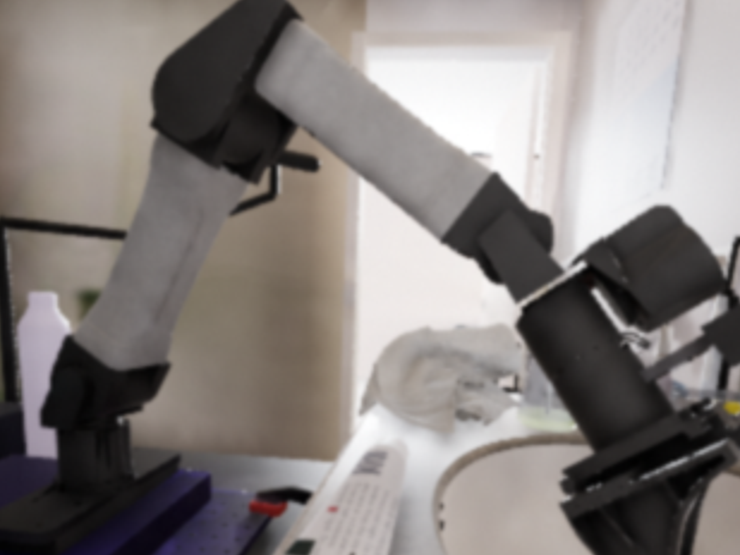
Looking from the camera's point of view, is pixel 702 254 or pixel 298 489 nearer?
pixel 702 254

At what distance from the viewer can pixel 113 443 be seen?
442mm

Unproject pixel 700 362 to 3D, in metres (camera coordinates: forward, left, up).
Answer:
(0.834, -0.624, -0.169)

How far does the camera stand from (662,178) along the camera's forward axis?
1.11 meters

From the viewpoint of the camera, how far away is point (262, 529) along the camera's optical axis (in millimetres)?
489

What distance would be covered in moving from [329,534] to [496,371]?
1.422 feet

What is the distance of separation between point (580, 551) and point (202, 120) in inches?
21.10

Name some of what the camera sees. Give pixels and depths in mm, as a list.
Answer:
- white tube (367, 525): 269 mm
- white towel (417, 386): 573 mm

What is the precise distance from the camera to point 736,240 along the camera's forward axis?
2.095 ft

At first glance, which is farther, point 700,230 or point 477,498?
point 700,230

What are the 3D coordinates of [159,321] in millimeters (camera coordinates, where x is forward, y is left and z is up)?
(429, 184, -47)

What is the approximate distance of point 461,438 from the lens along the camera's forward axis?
48.9cm

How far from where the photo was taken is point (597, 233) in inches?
61.44

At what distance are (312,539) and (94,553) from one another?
23.3 cm

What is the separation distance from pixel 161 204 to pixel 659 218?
0.37 metres

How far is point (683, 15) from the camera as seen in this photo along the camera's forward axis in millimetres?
1123

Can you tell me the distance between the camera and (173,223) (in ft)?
1.33

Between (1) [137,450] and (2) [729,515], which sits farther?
(1) [137,450]
